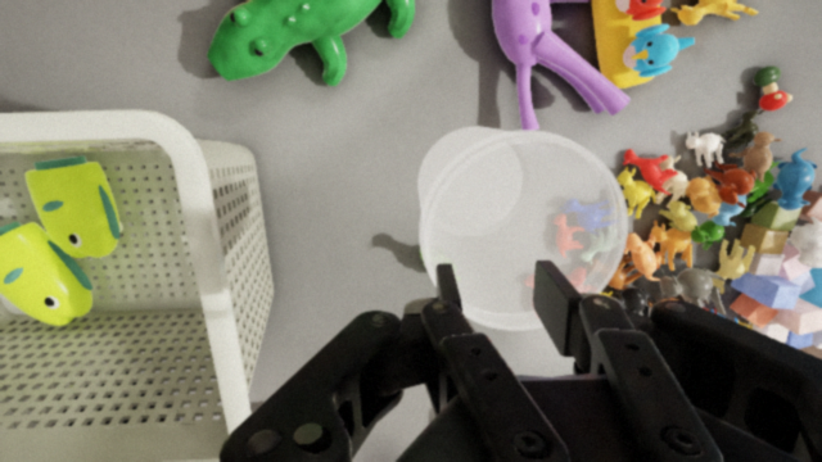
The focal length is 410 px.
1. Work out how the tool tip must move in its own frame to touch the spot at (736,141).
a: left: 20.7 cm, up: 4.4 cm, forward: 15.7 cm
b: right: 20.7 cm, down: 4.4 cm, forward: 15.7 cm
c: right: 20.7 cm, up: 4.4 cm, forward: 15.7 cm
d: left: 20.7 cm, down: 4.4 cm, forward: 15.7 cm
c
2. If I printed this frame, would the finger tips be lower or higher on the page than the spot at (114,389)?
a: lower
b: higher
b
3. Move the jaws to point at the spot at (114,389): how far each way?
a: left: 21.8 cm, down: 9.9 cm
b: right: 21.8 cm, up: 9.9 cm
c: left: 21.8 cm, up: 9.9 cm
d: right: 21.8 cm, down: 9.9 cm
a
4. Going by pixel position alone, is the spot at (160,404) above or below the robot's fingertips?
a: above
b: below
b
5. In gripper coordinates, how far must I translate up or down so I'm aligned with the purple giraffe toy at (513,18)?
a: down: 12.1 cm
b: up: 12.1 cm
b
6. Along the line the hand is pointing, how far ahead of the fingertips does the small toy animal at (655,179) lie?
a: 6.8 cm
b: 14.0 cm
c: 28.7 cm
b
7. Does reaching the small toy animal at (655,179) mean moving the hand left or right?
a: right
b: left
a
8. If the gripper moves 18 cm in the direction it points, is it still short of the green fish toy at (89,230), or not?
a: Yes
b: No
b
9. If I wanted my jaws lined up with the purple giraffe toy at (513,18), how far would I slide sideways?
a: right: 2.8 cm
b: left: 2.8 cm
a
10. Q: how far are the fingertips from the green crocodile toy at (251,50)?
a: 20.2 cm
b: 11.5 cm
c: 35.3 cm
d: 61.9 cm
a
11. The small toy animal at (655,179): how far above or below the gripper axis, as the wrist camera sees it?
up: 1.9 cm
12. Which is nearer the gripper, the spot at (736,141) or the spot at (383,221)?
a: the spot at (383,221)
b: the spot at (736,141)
a
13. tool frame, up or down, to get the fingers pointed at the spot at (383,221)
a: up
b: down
b
